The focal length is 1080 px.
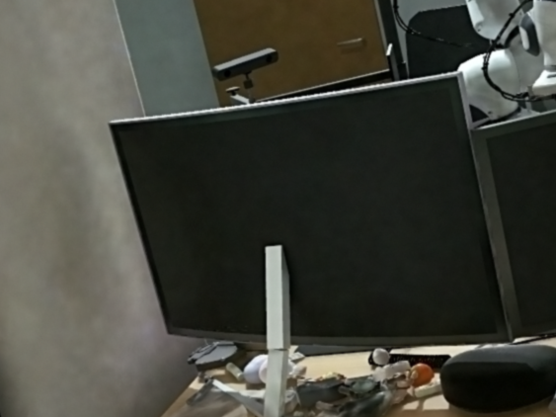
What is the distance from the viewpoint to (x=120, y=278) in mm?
2069

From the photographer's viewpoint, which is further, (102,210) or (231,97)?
(231,97)

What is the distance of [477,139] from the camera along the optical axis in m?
1.528

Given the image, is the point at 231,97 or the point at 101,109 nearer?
the point at 101,109

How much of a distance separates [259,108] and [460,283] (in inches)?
16.49

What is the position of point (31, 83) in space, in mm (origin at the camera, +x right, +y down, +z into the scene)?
(-430, -218, 1882)

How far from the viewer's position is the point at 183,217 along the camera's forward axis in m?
1.861

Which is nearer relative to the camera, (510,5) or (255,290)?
(255,290)

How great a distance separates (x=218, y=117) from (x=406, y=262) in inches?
15.54

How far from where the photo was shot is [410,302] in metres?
1.658

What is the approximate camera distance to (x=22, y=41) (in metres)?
1.874

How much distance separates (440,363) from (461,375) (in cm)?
18.6

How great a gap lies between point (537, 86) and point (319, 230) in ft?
1.909

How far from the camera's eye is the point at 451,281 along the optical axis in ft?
5.343

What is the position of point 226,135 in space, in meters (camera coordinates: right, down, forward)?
(-0.084, -0.118, 1.760)

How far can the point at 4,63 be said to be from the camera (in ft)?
5.963

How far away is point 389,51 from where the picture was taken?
2698mm
